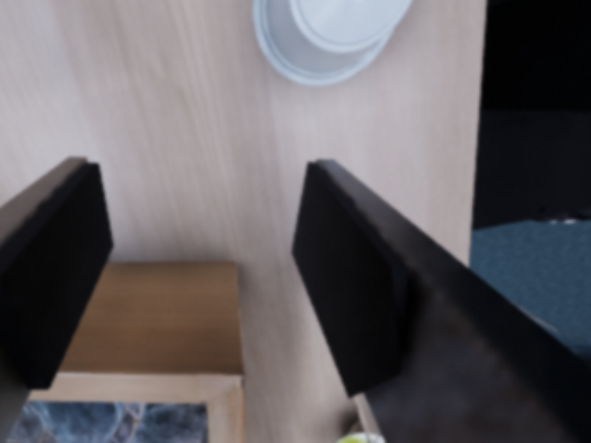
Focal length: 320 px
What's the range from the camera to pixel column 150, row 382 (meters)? Around 0.085 meters.
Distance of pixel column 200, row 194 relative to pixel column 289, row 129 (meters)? Around 0.049 meters.
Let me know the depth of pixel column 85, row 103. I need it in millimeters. Around 118 millimeters.
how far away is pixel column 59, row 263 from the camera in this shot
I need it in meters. Around 0.042 meters.
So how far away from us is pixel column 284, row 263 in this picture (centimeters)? Around 16.6 centimeters.
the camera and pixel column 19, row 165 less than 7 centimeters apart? Nope.
